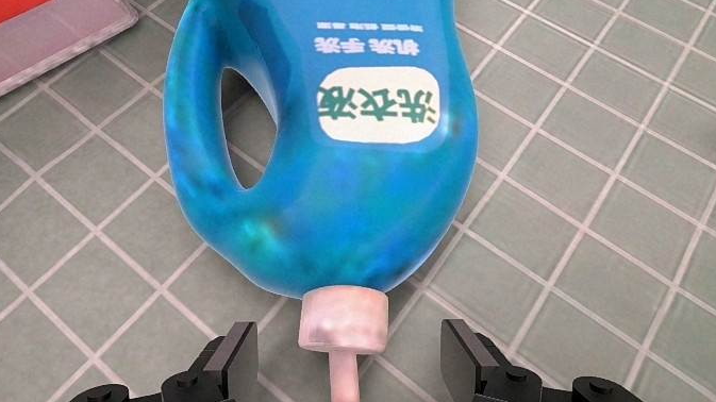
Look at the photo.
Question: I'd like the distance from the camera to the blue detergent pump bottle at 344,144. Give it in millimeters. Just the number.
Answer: 143

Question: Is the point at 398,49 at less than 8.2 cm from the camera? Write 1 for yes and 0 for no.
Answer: 0

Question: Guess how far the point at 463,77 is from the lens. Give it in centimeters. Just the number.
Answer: 16.0

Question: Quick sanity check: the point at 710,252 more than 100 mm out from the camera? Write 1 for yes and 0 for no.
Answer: 1

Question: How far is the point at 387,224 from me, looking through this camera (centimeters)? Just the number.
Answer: 13.9

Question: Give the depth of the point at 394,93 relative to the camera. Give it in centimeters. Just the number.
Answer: 15.0

